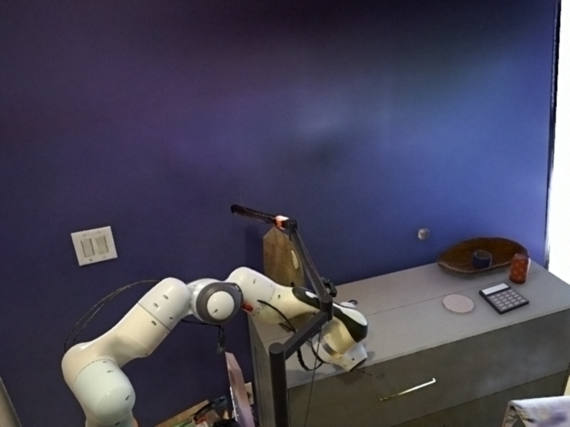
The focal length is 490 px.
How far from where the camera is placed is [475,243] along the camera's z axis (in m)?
2.232

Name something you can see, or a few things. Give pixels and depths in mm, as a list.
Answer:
- coaster (452, 302): 1941 mm
- switch plate (110, 254): 1702 mm
- can (516, 264): 1998 mm
- calculator (504, 299): 1923 mm

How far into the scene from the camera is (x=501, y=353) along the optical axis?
6.215 ft

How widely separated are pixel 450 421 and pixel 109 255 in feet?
4.907

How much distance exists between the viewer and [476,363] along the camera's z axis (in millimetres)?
1875

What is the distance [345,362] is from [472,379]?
781 millimetres

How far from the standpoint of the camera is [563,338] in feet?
6.499

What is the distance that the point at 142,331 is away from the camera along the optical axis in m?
1.157

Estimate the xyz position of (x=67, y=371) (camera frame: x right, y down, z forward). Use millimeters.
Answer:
(-516, 376, 1153)

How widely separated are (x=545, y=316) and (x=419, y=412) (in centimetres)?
61.4

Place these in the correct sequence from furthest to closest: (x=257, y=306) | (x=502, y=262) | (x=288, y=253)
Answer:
(x=502, y=262) → (x=288, y=253) → (x=257, y=306)

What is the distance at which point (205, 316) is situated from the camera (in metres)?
1.180

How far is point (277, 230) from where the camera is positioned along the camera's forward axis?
1.764m

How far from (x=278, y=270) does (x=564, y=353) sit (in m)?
1.280

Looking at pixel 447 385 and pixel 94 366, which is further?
pixel 447 385

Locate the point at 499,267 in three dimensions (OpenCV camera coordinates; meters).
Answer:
(0.921, 0.235, 2.089)

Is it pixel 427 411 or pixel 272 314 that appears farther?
pixel 427 411

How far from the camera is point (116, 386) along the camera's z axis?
107.5cm
